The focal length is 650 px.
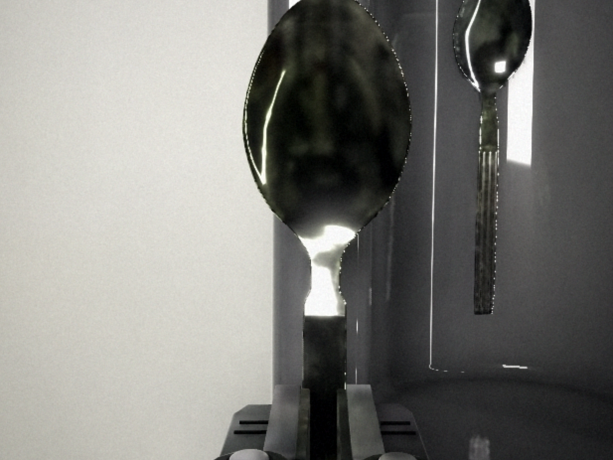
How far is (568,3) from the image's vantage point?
0.837 ft

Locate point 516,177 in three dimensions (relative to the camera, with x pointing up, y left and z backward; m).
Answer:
(0.022, -0.086, -0.266)

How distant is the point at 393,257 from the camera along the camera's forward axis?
253 mm

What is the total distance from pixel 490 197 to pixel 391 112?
16.1 cm

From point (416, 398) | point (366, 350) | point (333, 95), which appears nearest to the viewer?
point (333, 95)

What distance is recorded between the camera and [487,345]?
270 millimetres

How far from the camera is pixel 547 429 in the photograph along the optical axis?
0.214 metres

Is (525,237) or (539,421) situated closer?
(539,421)

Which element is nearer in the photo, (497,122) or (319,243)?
(319,243)

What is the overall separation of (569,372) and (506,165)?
87 mm

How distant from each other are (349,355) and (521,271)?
121 millimetres

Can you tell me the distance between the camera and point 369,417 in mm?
107

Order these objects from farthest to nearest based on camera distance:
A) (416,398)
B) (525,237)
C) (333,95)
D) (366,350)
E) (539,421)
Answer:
(525,237)
(416,398)
(539,421)
(366,350)
(333,95)

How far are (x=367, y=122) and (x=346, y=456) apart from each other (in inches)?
2.22

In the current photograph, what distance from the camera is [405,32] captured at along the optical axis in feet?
0.833

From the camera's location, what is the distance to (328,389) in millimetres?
122

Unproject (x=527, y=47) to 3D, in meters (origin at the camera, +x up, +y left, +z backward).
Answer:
(0.072, -0.087, -0.257)

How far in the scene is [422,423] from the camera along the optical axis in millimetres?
219

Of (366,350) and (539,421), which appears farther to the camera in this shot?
(539,421)

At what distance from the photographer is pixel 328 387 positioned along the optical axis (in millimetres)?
122

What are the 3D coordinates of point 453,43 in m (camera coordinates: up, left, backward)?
(0.074, -0.058, -0.257)

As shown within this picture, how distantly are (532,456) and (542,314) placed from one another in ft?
0.272
